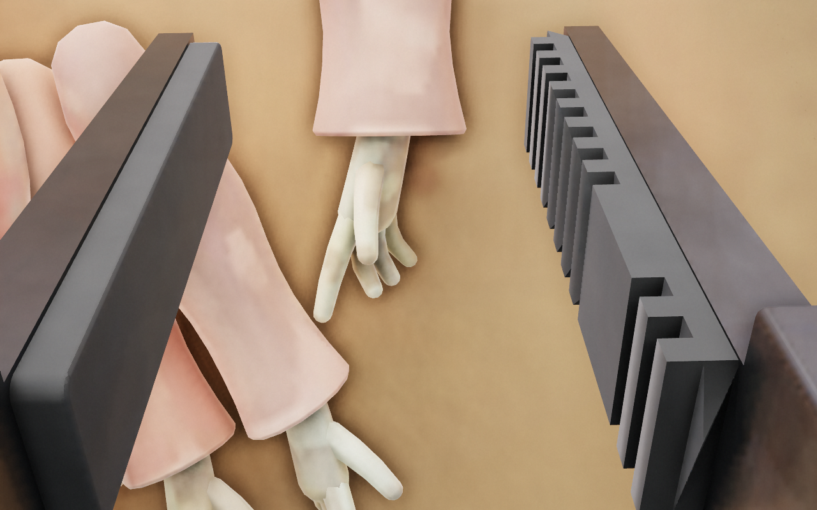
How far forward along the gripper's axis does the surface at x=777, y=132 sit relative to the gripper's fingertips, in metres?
0.035 meters

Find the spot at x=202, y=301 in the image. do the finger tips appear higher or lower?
Higher

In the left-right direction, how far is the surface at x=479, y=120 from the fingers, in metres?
0.015 meters to the right

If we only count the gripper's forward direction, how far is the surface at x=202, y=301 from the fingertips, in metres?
0.008 meters

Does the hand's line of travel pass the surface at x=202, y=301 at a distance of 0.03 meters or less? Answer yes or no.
No

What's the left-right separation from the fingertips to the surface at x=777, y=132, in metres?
0.060 meters to the right

